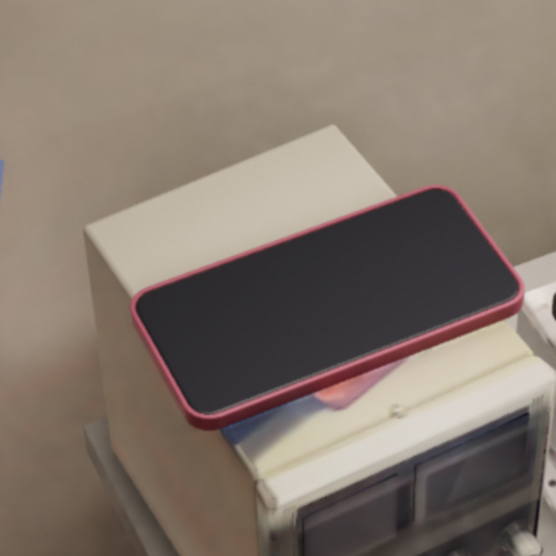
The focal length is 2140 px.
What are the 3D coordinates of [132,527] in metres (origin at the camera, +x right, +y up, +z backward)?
(-0.067, -0.115, -0.989)

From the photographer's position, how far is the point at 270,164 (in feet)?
3.03

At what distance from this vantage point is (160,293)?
2.833 ft

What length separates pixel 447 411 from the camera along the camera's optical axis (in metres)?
0.83

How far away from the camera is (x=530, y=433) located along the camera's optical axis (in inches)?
33.60

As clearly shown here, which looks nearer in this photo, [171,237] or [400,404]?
[400,404]

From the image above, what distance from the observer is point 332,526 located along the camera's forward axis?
2.707 ft

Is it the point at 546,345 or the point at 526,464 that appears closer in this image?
the point at 526,464

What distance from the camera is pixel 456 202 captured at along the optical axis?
35.10 inches

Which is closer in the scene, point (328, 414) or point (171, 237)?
point (328, 414)

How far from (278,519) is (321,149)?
0.19m

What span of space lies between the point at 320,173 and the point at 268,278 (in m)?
0.07

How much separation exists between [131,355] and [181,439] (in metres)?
0.05

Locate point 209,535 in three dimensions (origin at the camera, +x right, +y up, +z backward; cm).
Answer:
(-2.9, -10.9, -90.6)

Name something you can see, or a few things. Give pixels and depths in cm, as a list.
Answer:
- phone (271, 353): 84.0 cm

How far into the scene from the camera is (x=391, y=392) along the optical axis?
2.736ft

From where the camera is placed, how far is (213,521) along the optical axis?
35.05 inches

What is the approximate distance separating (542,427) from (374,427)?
0.08 metres
